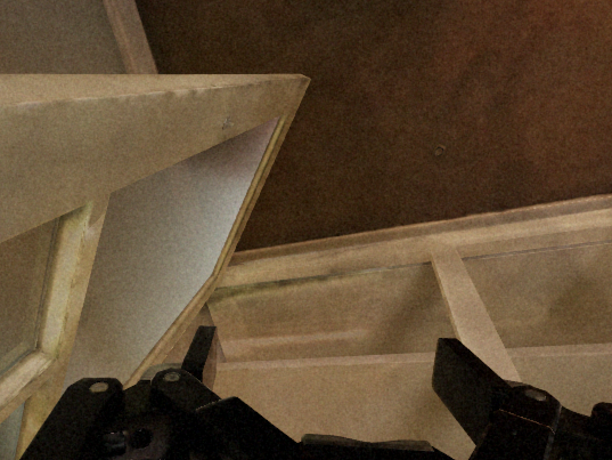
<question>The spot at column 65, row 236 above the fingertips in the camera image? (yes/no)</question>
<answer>Yes.</answer>
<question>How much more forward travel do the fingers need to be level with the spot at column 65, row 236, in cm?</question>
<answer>3.8</answer>
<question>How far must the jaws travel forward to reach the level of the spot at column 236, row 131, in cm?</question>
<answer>24.7</answer>
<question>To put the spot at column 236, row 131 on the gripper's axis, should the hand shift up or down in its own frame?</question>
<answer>up</answer>
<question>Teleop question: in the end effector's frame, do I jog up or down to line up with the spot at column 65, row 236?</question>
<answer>up</answer>
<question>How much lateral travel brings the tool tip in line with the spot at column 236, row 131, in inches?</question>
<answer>2.1 to the left</answer>
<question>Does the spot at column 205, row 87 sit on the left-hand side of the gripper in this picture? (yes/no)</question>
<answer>Yes.</answer>
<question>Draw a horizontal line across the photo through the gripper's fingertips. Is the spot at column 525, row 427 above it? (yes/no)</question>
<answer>No.</answer>
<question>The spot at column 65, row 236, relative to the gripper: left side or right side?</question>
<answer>left</answer>
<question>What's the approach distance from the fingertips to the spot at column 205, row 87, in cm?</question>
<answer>11.9</answer>
